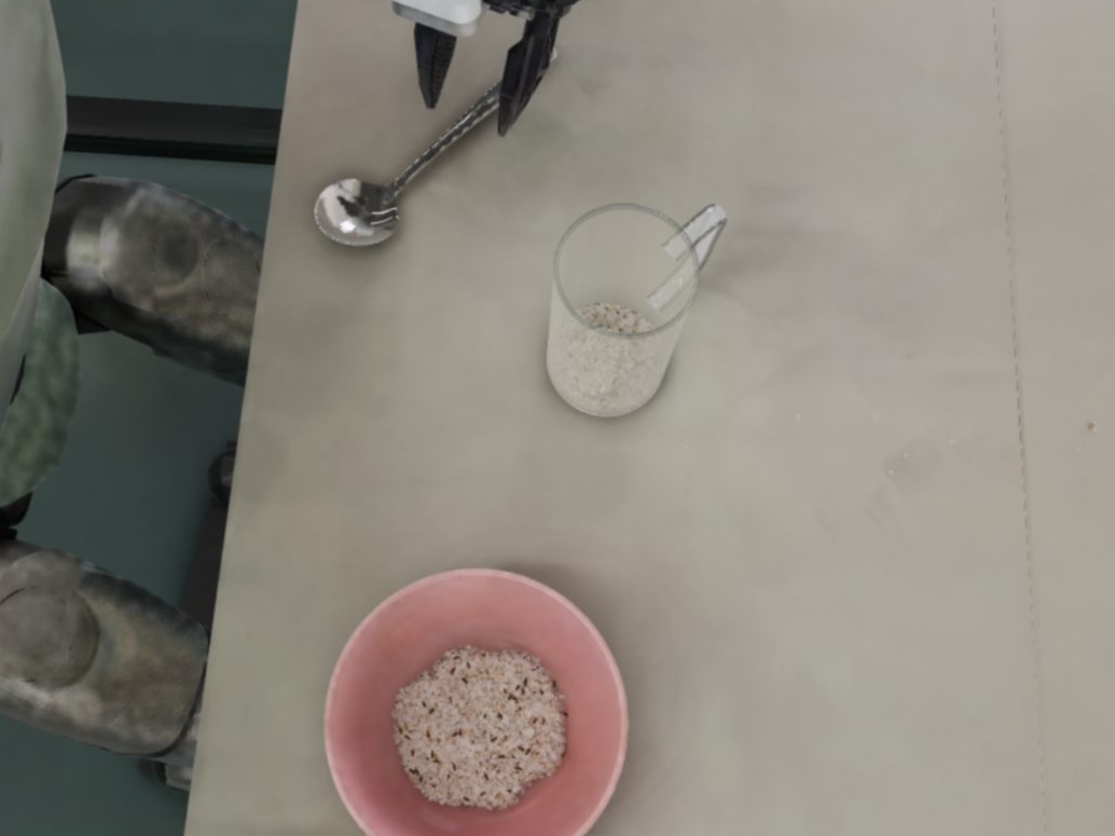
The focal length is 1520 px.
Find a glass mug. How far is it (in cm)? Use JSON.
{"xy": [609, 375], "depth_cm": 71.0}
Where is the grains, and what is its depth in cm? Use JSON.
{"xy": [507, 739], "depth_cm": 70.4}
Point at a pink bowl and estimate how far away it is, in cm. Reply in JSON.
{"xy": [540, 828], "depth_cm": 68.3}
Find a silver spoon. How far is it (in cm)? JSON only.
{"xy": [338, 205], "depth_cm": 80.8}
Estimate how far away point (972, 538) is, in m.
0.756
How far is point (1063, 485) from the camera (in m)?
0.766
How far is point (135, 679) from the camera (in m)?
0.875
